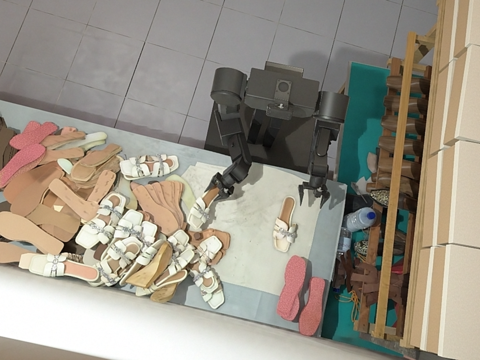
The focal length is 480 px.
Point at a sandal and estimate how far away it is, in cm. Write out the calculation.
Position in the image: (39, 263)
Edges: (30, 262), (98, 270)
Size in pixels = sqrt((98 - 30)^2 + (270 - 262)^2) = 68 px
True size ≈ 24.2 cm
Distance from the camera = focal length * true size / size in pixels = 480 * 24.2 / 68 = 170.8 cm
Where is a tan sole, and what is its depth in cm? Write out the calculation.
Position in the image: (85, 171)
Edges: (73, 168), (91, 173)
Size in pixels = sqrt((91 - 73)^2 + (173 - 168)^2) = 19 px
True size ≈ 7.9 cm
Distance from the camera = focal length * true size / size in pixels = 480 * 7.9 / 19 = 199.6 cm
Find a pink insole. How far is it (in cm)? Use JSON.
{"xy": [30, 154], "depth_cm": 194.5}
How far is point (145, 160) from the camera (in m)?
2.180
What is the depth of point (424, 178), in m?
1.641
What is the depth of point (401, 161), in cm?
194.7
